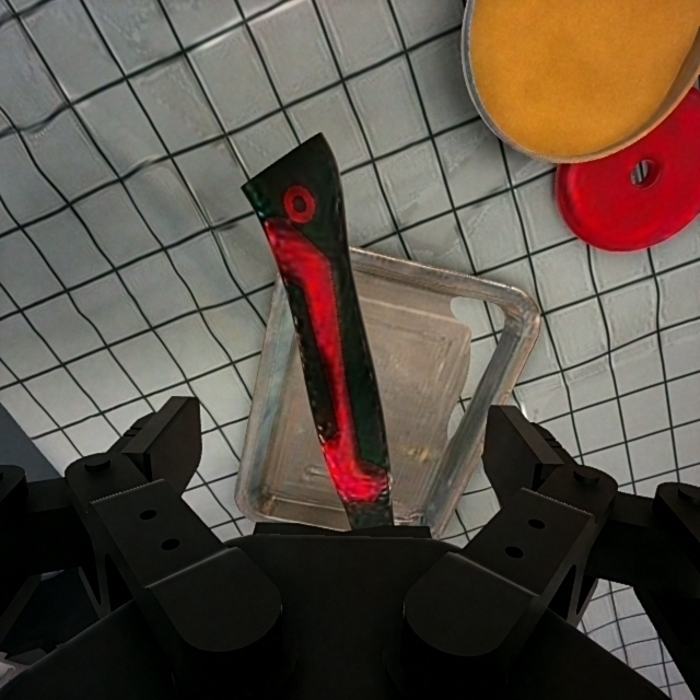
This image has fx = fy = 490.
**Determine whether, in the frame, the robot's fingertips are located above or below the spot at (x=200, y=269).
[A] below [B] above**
A

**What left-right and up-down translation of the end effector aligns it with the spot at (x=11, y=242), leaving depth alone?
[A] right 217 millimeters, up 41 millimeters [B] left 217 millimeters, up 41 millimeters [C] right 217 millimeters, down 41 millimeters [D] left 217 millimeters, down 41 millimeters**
B

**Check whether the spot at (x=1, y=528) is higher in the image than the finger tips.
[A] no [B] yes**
A

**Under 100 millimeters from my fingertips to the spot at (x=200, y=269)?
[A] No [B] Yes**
A

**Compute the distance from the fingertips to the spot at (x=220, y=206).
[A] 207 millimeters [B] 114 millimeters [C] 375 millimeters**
A

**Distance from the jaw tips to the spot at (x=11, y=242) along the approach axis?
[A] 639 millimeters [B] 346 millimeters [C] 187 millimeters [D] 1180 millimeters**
C

